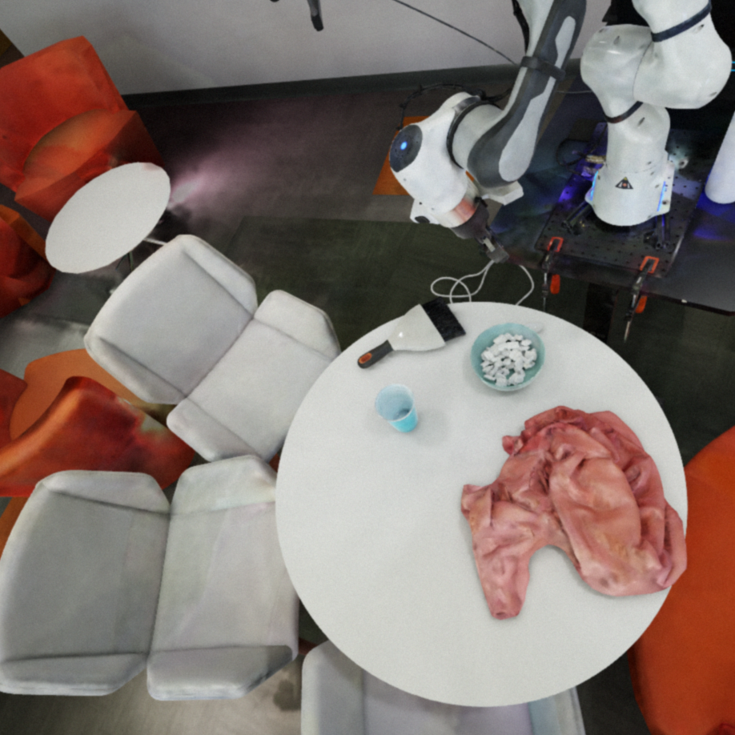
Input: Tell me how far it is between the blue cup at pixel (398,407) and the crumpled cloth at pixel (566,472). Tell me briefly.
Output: 42 centimetres
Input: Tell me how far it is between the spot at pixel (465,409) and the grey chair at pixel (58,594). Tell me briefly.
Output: 115 centimetres
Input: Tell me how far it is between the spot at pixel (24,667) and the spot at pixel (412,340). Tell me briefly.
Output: 120 centimetres
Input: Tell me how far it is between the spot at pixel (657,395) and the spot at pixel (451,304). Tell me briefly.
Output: 98 centimetres
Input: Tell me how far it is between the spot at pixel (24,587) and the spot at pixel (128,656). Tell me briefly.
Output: 34 centimetres
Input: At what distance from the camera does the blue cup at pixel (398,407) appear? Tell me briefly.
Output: 122 centimetres or so.
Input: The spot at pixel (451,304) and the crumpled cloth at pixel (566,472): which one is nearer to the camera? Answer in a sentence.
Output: It's the crumpled cloth at pixel (566,472).
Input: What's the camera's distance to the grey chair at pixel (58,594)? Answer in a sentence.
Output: It's roughly 130 centimetres from the lens.
